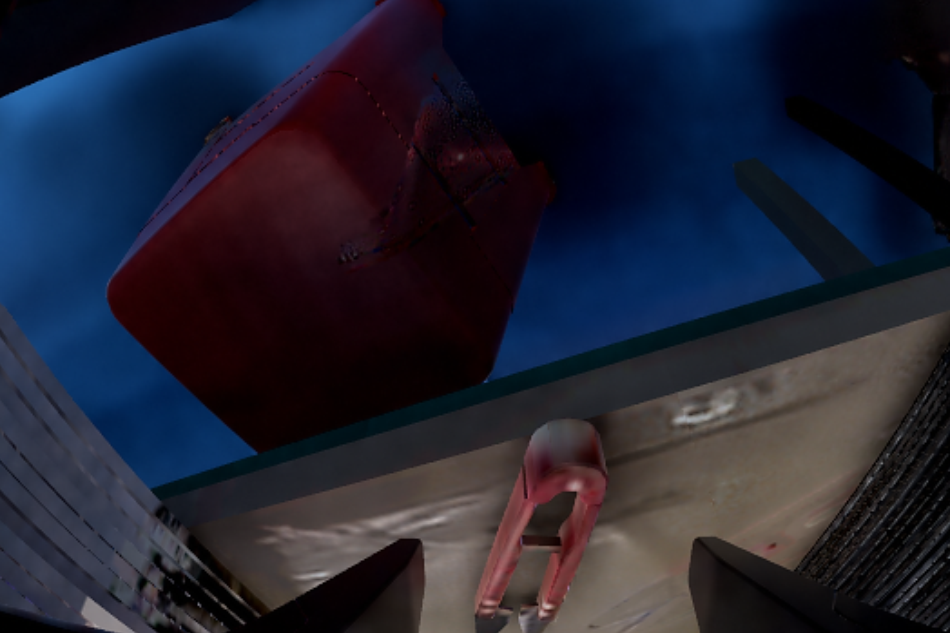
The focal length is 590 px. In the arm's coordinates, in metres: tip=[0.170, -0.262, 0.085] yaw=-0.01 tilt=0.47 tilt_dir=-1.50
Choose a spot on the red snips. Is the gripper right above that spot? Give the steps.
Red snips: at (559, 463)
Going straight down, the gripper lands at: (547, 460)
Offset right in the image ~ 0.001 m
Offset up in the image ~ 0.013 m
Image right, in the arm's axes = (cos(yaw), sin(yaw)) = (cos(-0.01), sin(-0.01)) = (1.000, -0.010)
Image up, in the arm's axes = (-sin(yaw), cos(yaw)) = (0.010, 1.000)
Move = offset right * image right + offset up * image up = 0.001 * (1.000, -0.010) + 0.013 * (0.010, 1.000) = (0.001, 0.013) m
Target = tip + move = (0.170, -0.262) + (0.001, 0.013) = (0.171, -0.249) m
Distance to move = sqrt(0.001**2 + 0.013**2) = 0.013 m
Lined up (within 0.02 m)? 0.013 < 0.02, so yes
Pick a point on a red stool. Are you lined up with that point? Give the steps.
Red stool: at (310, 283)
Going straight down, the gripper lands at: (547, 460)
Offset right in the image ~ -0.152 m
Offset up in the image ~ -0.116 m (as if seen from straight overhead; perspective puts the point's pixel above the landing spot)
Image right, in the arm's axes = (cos(yaw), sin(yaw)) = (cos(-0.01), sin(-0.01)) = (1.000, -0.010)
Image up, in the arm's axes = (-sin(yaw), cos(yaw)) = (0.010, 1.000)
Move = offset right * image right + offset up * image up = -0.152 * (1.000, -0.010) + (-0.116) * (0.010, 1.000) = (-0.153, -0.114) m
Target = tip + move = (0.170, -0.262) + (-0.153, -0.114) = (0.017, -0.376) m
Distance to move = sqrt((-0.153)**2 + (-0.114)**2) = 0.191 m
Lined up (within 0.02 m)? 0.191 >= 0.02, so no
